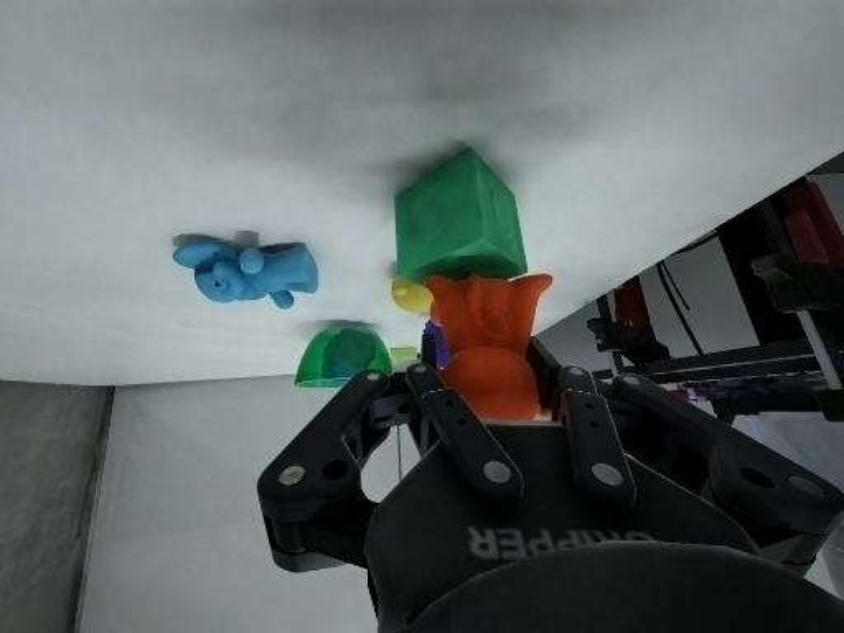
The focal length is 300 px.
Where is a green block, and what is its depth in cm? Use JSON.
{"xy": [460, 198], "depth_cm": 14.7}
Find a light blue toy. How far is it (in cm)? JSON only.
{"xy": [257, 274], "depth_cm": 22.3}
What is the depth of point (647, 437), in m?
0.12
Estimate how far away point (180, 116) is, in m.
0.13
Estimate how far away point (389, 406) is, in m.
0.12
